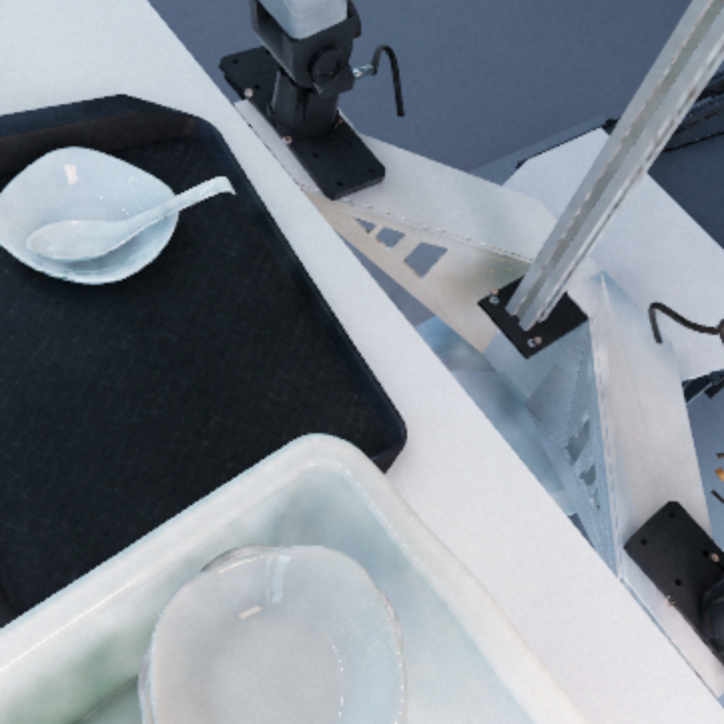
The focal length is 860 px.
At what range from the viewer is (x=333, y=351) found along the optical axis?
72.1cm

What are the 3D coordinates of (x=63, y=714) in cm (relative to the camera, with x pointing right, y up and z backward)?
(-16.9, -20.1, -53.4)

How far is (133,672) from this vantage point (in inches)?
22.09

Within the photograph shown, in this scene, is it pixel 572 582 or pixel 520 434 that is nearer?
pixel 572 582

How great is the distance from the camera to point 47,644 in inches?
17.10

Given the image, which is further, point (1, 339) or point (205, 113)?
point (205, 113)

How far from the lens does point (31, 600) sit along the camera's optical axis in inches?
22.89

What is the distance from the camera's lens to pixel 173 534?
18.50 inches

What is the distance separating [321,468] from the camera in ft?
1.673

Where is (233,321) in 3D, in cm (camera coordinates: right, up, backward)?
(-10.2, 3.4, -71.6)

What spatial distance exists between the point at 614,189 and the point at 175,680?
17.25 inches

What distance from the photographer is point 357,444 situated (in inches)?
26.85

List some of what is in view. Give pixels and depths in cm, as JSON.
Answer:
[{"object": "white spoon", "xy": [43, 243], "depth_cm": 69.4}]

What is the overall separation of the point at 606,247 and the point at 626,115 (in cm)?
30.2

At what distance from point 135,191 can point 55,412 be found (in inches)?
7.97

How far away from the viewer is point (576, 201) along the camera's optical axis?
2.175ft

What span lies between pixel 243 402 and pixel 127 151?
10.58 inches

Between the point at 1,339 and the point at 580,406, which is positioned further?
the point at 580,406
